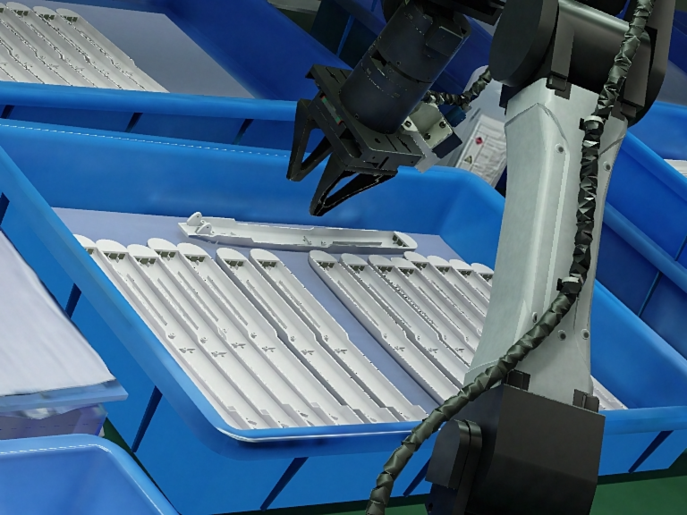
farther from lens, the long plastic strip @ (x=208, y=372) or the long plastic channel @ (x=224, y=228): the long plastic channel
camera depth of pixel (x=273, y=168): 1.39 m
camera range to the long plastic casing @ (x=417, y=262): 1.47 m
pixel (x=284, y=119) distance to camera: 1.51 m
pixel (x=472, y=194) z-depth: 1.56 m
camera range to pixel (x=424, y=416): 1.22 m
